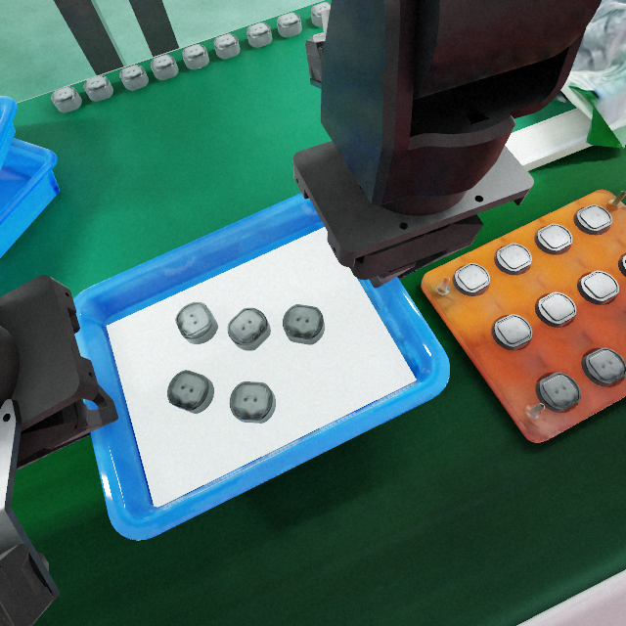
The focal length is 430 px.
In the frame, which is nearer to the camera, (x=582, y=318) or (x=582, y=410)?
(x=582, y=410)

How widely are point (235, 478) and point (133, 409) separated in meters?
0.094

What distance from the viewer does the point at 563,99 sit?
0.425m

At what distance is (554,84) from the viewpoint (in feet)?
0.515

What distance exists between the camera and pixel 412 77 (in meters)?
0.132

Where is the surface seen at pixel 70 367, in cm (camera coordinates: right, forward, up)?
(-10.2, 18.2, -2.3)

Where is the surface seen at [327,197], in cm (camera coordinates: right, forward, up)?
(0.7, 20.2, 5.4)

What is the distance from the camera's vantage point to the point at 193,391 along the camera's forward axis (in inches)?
10.94

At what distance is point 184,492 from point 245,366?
87 millimetres

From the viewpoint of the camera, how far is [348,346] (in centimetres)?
29.3

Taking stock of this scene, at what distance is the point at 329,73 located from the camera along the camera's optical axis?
16.8cm

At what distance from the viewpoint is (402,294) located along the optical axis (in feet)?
0.924

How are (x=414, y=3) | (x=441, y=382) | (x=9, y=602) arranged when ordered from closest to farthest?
(x=414, y=3)
(x=9, y=602)
(x=441, y=382)

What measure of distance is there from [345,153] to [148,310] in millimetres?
207

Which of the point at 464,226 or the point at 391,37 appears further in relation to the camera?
the point at 464,226

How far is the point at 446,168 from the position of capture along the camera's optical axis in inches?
6.37

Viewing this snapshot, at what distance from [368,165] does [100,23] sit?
0.683 m
